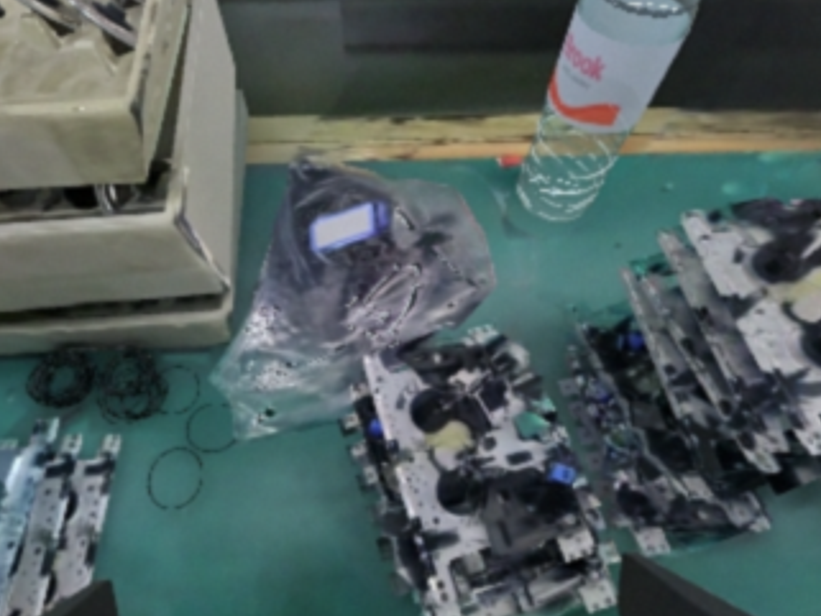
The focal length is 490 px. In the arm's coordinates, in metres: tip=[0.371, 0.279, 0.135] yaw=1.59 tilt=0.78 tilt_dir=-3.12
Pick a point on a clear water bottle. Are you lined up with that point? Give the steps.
Clear water bottle: pixel (640, 26)
Where the gripper would land, going straight down: (377, 588)
Error right in the image ≈ 0.148 m
Error up in the image ≈ 0.243 m
Image right, in the arm's axes = (cos(yaw), sin(yaw)) = (cos(1.59), sin(1.59)) = (-0.019, 1.000)
Image up, in the arm's axes = (-sin(yaw), cos(yaw)) = (-1.000, -0.019)
Move = error right × image right + error up × image up = 0.148 × (-0.019, 1.000) + 0.243 × (-1.000, -0.019) = (-0.246, 0.143) m
Goal = tip + move = (0.371, 0.279) + (-0.246, 0.143) = (0.125, 0.422) m
Length of the move = √((-0.246)² + 0.143²) = 0.285 m
Lined up (within 0.02 m)? 0.285 ≥ 0.02, so no
